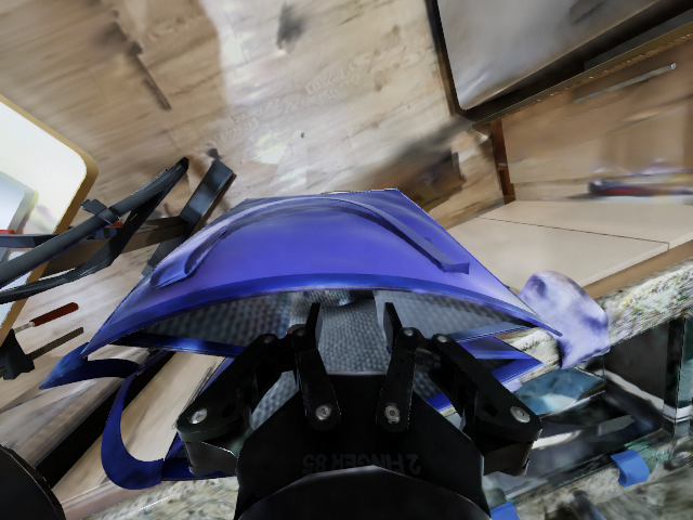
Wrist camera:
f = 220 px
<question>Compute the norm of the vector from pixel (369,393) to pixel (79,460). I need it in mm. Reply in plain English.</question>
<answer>The real-world distance between pixel (369,393) and pixel (79,460) is approximately 1043 mm.</answer>
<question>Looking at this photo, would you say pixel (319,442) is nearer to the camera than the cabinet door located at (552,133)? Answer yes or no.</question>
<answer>yes</answer>
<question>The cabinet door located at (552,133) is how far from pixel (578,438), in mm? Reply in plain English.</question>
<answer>The estimated distance from the cabinet door located at (552,133) to pixel (578,438) is 963 mm.</answer>
